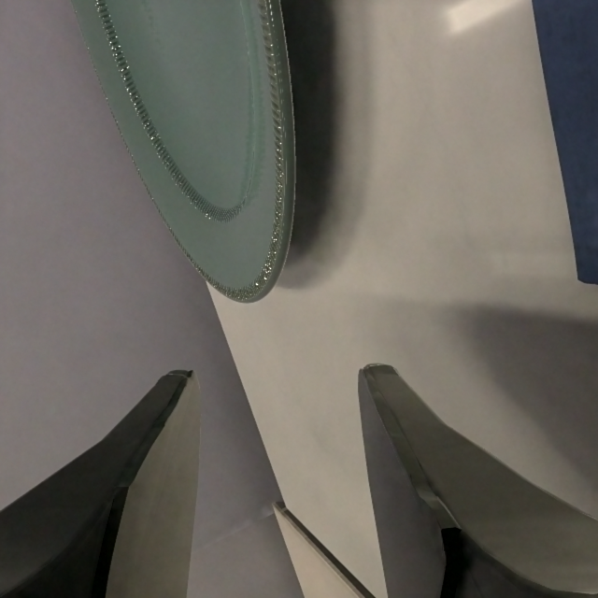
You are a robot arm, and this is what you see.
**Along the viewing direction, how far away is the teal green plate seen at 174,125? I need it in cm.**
28.9

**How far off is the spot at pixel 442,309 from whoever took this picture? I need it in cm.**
16.4

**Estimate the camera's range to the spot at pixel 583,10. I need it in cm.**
9.5

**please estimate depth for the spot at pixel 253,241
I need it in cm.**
21.0

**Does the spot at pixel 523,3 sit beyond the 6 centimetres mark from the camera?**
yes

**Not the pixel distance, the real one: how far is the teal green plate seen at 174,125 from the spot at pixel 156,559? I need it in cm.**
21.9

